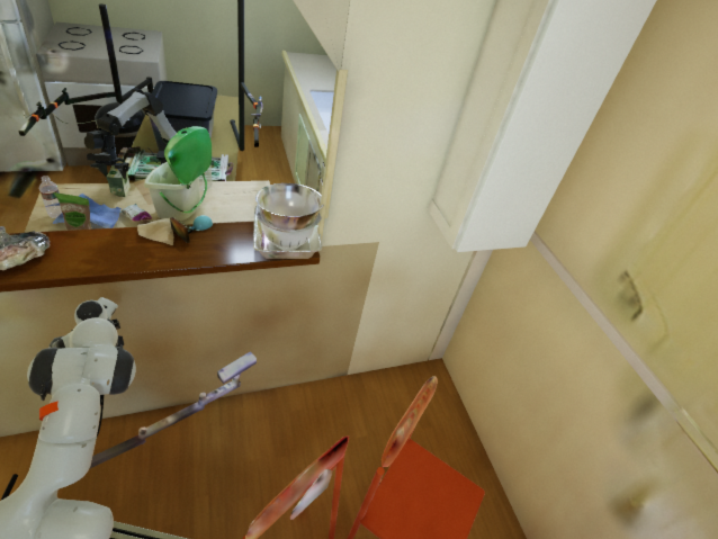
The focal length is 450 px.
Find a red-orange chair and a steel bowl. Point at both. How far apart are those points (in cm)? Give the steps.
Red-orange chair: pixel (400, 510), depth: about 173.6 cm
Steel bowl: pixel (303, 207), depth: about 189.3 cm
Difference in the image plane: about 124.4 cm
Depth difference = 189.3 - 173.6 = 15.7 cm
Total distance = sqrt(difference in the image plane^2 + depth difference^2) = sqrt(124.4^2 + 15.7^2) = 125.4 cm
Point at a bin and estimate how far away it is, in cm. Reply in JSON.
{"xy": [191, 159], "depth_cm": 191.9}
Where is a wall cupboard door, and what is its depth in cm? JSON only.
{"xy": [528, 19], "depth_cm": 130.1}
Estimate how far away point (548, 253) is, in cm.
189.1
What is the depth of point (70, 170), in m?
3.618
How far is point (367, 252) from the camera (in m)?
2.035
